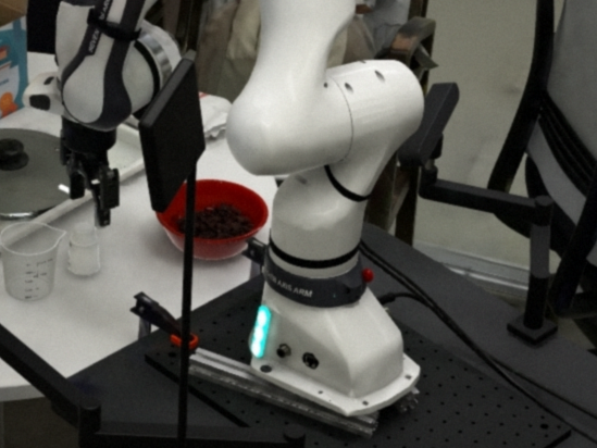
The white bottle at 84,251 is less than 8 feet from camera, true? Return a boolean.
False
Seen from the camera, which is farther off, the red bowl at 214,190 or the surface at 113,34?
The red bowl at 214,190.
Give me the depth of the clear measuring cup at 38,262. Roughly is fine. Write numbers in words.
Ten feet.
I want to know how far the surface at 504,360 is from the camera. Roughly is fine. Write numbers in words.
Nine feet.
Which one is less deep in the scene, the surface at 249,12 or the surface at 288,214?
The surface at 288,214.
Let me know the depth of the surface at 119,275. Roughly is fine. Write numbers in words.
Ten feet.
